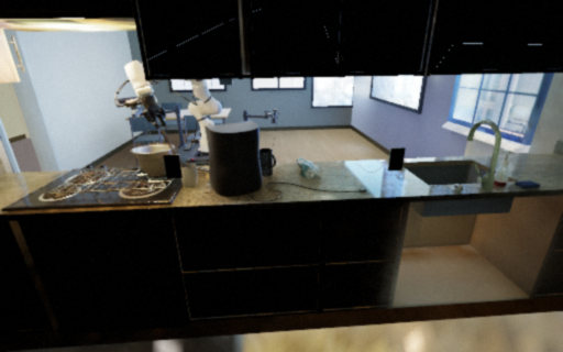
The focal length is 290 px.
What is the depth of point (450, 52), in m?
1.245
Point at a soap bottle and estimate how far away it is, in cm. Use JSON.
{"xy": [499, 177], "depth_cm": 157.0}
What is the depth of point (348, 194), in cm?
151.9
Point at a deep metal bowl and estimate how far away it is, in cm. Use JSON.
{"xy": [159, 166], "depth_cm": 164.7}
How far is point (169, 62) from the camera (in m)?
1.180
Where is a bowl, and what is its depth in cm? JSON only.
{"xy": [162, 149], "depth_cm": 178.1}
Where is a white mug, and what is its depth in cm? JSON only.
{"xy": [188, 178], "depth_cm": 158.7}
